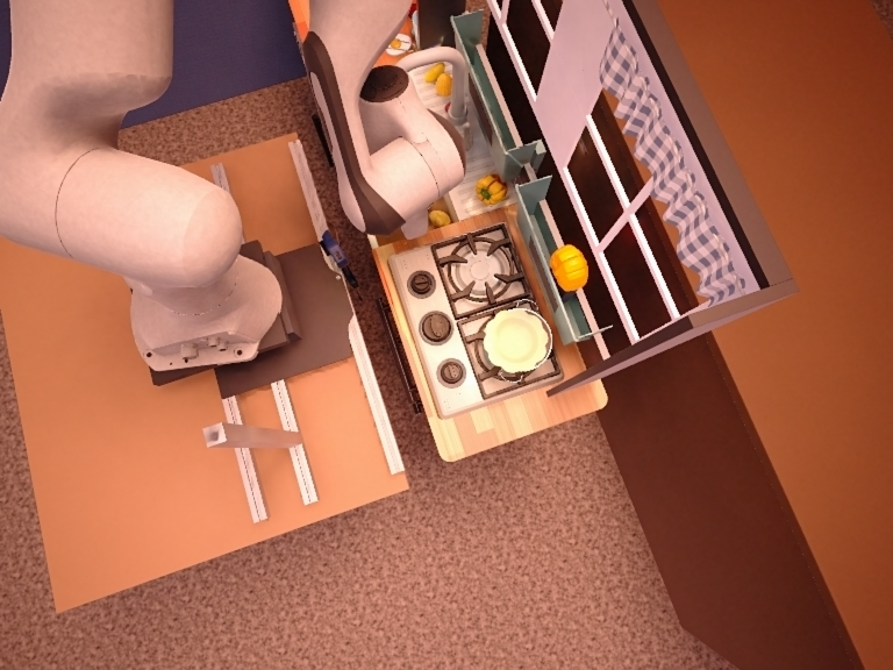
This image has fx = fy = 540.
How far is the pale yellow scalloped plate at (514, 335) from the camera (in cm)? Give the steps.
Physical size ≈ 9.8 cm
Edge pixels: (483, 345), (547, 336)
Apparent size = √((547 − 483)² + (345 − 336)²) = 65 px
Depth = focal length × physical size ÷ apparent size = 540 × 9.8 ÷ 65 = 81.4 cm
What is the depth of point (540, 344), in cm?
82.5
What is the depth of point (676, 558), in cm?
121.1
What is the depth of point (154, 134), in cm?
158.1
